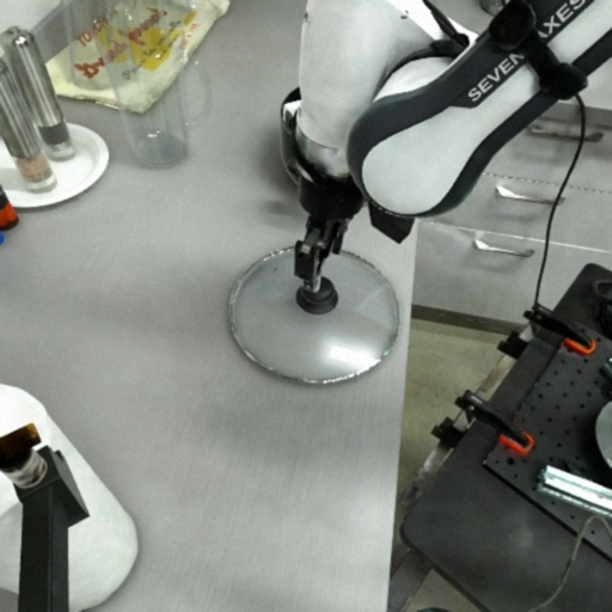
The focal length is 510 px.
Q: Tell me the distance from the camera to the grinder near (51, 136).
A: 87.6 cm
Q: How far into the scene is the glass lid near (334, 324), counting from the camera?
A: 70.3 cm
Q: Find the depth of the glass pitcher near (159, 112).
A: 82.9 cm
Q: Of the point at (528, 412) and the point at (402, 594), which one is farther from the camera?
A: The point at (402, 594)
